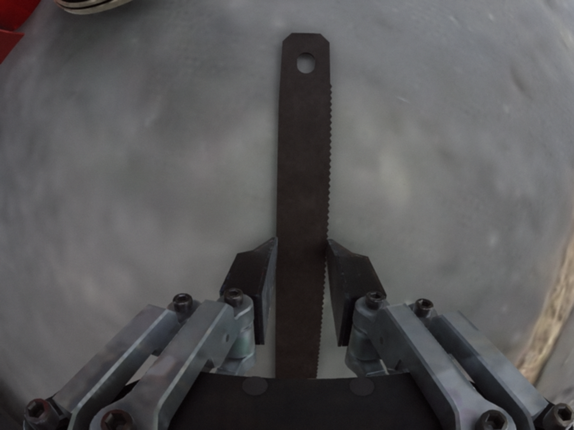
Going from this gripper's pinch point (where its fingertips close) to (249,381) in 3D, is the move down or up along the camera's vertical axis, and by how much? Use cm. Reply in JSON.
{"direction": "down", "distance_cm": 1.7}

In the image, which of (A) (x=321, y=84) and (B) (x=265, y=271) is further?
(A) (x=321, y=84)

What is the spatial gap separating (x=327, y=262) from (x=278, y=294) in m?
0.033

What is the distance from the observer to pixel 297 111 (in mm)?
123

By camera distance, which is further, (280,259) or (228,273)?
(280,259)

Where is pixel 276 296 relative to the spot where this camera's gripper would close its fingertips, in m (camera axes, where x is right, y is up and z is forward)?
(-0.013, -0.028, 0.002)

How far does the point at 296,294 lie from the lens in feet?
0.450

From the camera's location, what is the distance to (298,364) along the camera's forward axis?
0.474 ft

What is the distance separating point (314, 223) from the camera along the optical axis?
0.131 metres

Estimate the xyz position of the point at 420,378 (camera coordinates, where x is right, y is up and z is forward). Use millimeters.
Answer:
(24, -29, 40)

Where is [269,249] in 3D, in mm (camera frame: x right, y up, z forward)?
(-7, -14, 110)

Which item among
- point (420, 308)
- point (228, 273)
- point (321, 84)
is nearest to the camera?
point (420, 308)

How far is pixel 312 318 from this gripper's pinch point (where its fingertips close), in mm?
41

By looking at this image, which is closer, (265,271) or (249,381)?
(249,381)

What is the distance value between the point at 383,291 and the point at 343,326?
0.016m

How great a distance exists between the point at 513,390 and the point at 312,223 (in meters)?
0.109

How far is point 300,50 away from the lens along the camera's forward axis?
118mm

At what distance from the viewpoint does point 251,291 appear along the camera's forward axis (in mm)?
76

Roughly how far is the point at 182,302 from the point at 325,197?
0.278ft

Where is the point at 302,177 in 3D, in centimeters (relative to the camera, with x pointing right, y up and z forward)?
(0.7, 1.8, 12.8)

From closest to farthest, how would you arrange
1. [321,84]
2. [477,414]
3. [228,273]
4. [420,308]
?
[477,414] → [420,308] → [228,273] → [321,84]

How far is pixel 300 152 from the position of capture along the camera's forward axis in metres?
0.126

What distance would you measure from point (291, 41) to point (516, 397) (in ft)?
0.493

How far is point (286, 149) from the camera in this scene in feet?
0.414

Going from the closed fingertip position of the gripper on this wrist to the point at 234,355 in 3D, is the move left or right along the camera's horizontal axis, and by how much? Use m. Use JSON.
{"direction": "left", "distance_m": 0.022}

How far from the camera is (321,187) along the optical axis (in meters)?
0.128

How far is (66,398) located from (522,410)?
0.072m
